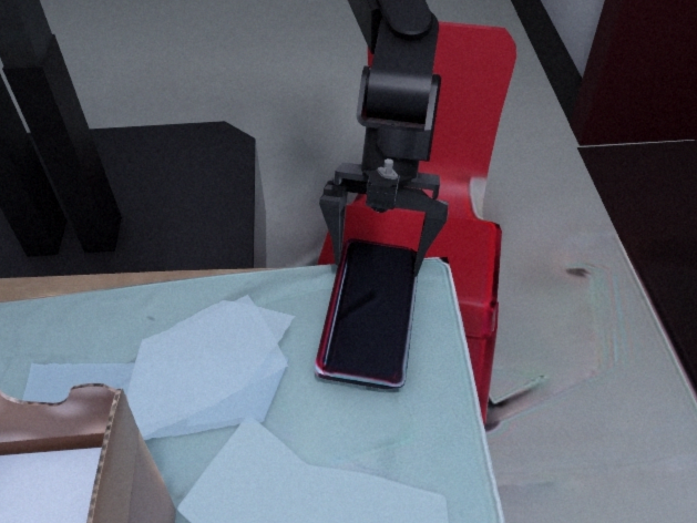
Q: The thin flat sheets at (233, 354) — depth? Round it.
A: Looking through the camera, the thin flat sheets at (233, 354) is about 61 centimetres away.
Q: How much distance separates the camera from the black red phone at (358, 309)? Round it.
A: In this image, the depth of the black red phone at (358, 309) is roughly 67 centimetres.
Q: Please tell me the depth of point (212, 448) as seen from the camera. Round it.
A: Measured from the camera, point (212, 448) is 60 centimetres away.
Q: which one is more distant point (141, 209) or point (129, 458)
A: Measured from the camera, the farther of point (141, 209) and point (129, 458) is point (141, 209).
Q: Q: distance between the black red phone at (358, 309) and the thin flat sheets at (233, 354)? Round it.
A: Between the black red phone at (358, 309) and the thin flat sheets at (233, 354), the distance is 13 centimetres.
